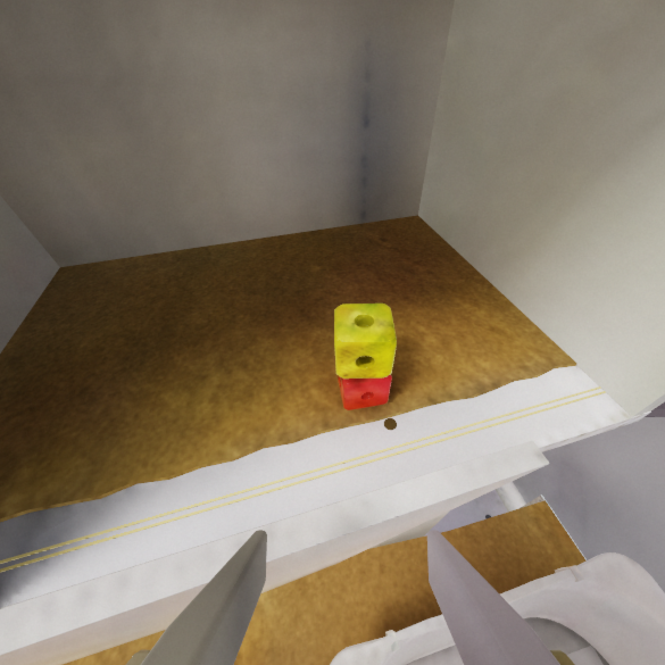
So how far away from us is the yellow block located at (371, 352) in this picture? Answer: 17.3 cm
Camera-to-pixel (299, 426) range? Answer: 20.7 cm
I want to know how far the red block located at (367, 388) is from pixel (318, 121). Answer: 31.0 cm
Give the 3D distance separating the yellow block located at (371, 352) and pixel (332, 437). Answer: 7.2 cm
